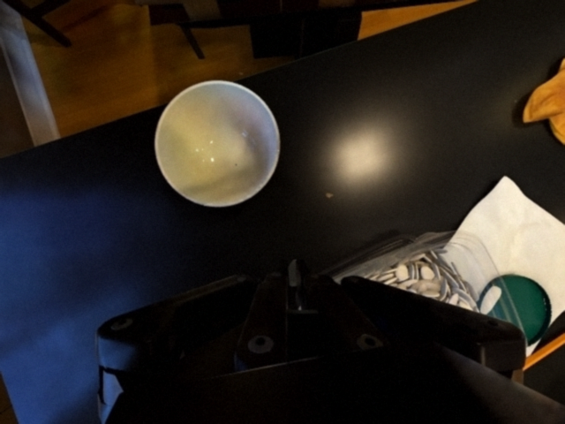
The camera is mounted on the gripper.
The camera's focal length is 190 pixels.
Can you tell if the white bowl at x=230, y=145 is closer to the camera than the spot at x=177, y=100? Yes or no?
no
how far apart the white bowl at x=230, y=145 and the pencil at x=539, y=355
453 mm
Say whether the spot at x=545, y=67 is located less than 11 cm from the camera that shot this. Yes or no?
no
